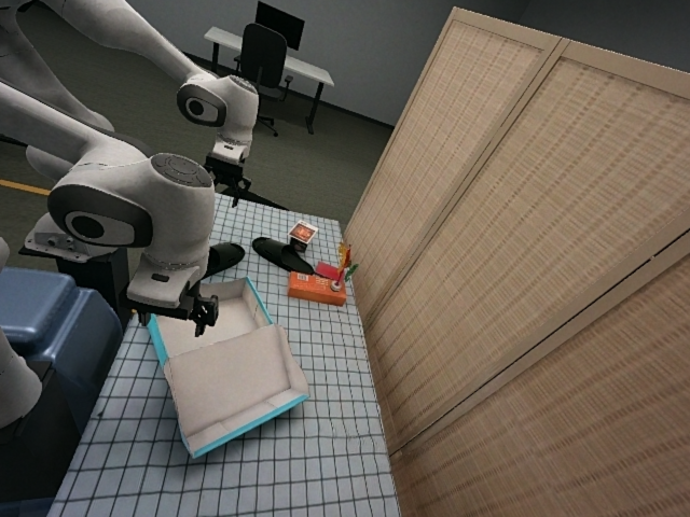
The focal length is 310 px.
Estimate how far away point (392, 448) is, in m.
1.140
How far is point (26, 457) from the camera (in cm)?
67.4
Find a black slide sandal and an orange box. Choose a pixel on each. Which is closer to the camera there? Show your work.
Black slide sandal: pixel (285, 257), depth: about 124.7 cm
Orange box: pixel (306, 288), depth: about 111.2 cm
Comparison: 111.2 < 124.7
Closer to the camera: orange box
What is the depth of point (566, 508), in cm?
64.9
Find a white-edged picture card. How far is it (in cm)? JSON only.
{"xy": [302, 234], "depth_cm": 127.5}
